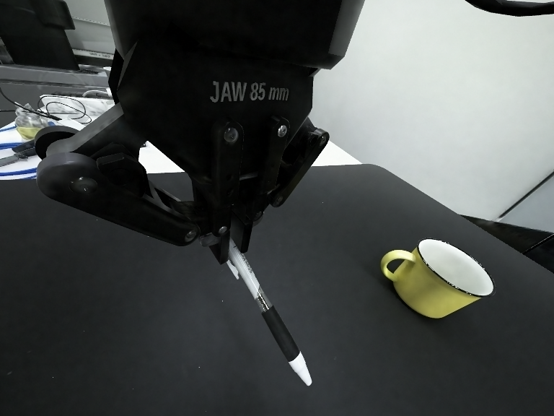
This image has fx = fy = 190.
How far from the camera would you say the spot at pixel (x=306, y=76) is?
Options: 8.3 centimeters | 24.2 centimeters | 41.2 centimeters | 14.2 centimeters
8.3 centimeters
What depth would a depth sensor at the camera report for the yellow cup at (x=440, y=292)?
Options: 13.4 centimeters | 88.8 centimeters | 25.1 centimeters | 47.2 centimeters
25.1 centimeters
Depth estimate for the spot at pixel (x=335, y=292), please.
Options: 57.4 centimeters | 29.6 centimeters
29.6 centimeters
